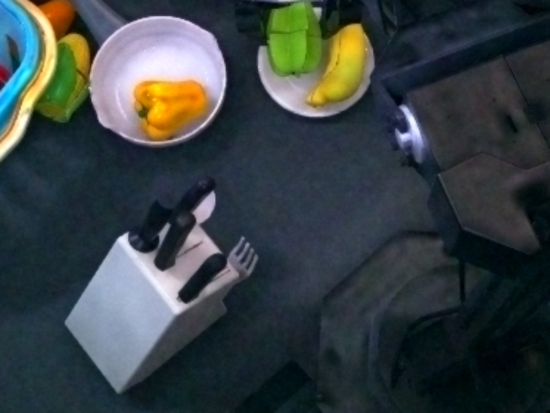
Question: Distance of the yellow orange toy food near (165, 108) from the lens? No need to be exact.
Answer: Around 86 cm.

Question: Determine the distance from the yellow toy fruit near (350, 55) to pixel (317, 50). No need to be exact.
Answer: Around 3 cm.

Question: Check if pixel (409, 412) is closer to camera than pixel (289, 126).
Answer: Yep.

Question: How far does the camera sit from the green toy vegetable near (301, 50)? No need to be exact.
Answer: Around 86 cm.

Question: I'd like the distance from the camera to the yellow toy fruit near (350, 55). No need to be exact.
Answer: Around 87 cm.

